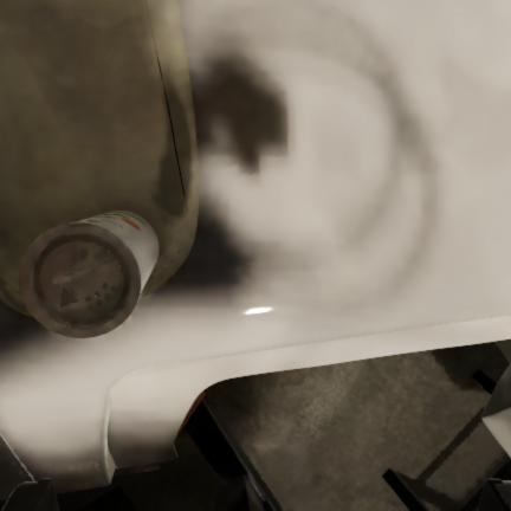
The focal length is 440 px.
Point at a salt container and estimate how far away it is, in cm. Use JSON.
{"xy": [63, 265], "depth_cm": 15.7}
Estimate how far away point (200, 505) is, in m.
1.288
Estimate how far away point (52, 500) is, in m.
0.087
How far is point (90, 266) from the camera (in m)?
0.157
